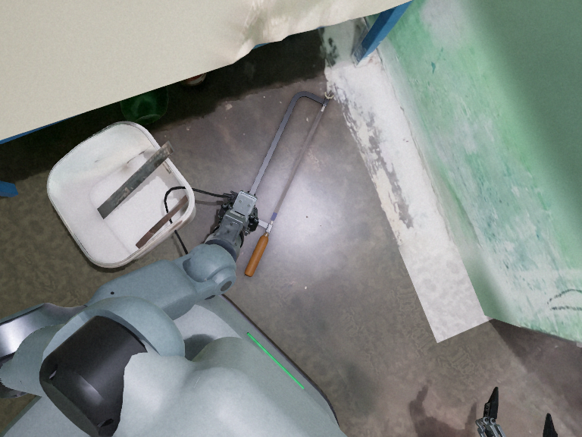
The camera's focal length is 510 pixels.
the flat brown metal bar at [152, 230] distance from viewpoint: 1167 millimetres
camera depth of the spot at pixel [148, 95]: 1148 millimetres
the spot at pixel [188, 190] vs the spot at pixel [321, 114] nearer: The spot at pixel [188, 190]
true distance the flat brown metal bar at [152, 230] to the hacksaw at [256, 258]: 250 millimetres
